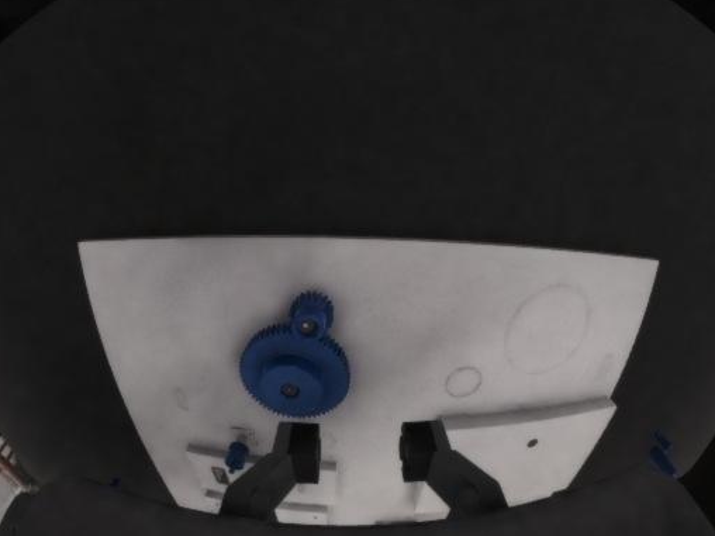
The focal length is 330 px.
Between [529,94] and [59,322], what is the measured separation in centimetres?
35.1

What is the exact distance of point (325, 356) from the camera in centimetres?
16.5

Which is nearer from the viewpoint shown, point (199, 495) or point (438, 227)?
point (438, 227)

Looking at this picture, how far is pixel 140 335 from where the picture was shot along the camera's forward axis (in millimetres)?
174

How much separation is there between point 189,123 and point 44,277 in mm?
173

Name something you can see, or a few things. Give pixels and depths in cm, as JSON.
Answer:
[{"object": "small blue gear", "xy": [308, 308], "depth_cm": 15.1}, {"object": "big blue round gear", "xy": [327, 387], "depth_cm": 17.2}]

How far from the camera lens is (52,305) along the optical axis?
0.573ft

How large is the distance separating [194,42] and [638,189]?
271 millimetres

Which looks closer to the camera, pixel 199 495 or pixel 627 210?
pixel 627 210

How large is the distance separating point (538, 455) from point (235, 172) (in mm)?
275

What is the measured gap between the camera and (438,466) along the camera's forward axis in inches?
3.60

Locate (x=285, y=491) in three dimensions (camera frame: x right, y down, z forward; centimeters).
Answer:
(-2.4, 7.6, 9.1)

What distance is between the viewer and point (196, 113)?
14.1 cm

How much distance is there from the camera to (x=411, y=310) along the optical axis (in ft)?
0.551

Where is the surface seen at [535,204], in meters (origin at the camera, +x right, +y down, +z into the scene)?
(0.095, -0.035, 0.156)

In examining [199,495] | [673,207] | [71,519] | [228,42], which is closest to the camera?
[71,519]

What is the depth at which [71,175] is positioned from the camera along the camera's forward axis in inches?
5.75

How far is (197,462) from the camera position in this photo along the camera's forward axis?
7.86 inches
